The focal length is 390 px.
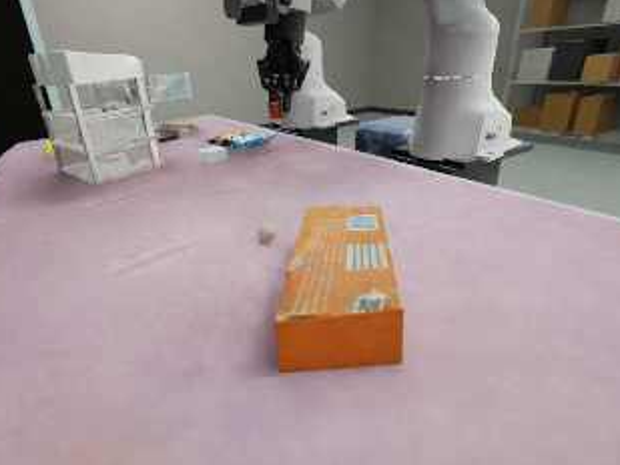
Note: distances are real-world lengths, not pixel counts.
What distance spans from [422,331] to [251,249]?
22.1cm

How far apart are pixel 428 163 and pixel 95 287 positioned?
0.626 metres

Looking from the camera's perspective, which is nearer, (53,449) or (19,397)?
(53,449)

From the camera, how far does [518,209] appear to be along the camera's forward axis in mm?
558

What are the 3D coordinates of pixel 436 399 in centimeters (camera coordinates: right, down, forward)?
(8.0, 11.0, 26.4)

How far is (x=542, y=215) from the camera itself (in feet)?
1.764

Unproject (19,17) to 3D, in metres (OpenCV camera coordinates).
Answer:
(-1.097, -0.810, 1.383)

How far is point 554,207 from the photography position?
56.1 centimetres

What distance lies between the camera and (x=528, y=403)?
0.263 m

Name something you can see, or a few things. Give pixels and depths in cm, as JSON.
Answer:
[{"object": "orange carton box", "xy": [352, 295], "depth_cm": 28.9}]

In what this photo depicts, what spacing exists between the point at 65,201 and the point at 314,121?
695mm

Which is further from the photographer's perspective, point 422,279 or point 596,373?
point 422,279

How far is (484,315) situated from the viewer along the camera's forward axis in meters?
0.347

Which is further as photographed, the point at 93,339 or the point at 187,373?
the point at 93,339

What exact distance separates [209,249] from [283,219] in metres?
0.123

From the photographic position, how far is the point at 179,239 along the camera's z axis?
49.7cm

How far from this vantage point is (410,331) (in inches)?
12.90

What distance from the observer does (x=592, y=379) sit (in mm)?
283
